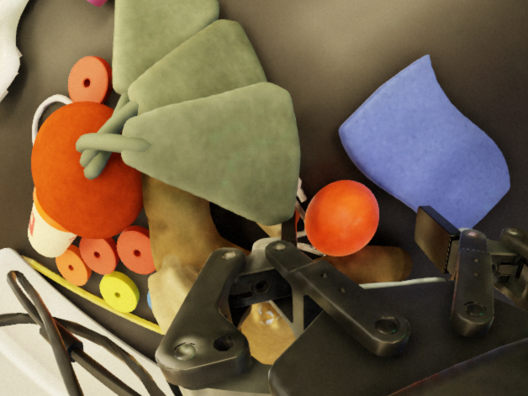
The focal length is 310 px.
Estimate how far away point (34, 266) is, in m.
0.210
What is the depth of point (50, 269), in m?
0.219
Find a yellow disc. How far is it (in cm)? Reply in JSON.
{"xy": [117, 285], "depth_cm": 20.9}
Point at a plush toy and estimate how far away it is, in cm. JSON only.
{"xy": [86, 151], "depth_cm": 11.8}
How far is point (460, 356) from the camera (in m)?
0.062
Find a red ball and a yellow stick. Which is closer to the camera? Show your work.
Red ball: at (355, 219), depth ≈ 15.1 cm
Yellow stick: at (39, 266), depth ≈ 21.1 cm
Compare the depths: 15.1 < 21.1
Closer: red ball
